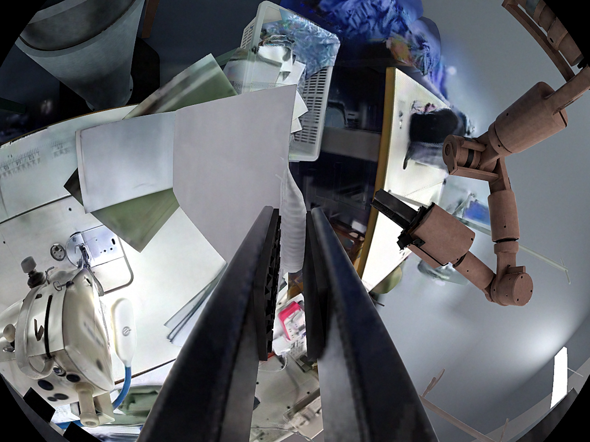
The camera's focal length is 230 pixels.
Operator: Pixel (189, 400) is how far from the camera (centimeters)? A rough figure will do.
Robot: roughly 2 centimeters
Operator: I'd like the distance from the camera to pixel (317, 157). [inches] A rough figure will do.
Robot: roughly 32 inches
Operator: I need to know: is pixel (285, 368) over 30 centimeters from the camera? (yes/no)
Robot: yes
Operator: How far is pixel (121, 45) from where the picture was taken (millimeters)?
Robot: roughly 180 millimeters
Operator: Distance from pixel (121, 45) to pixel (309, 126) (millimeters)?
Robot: roughly 697 millimeters
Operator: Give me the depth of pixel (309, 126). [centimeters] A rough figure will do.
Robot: roughly 80 centimeters
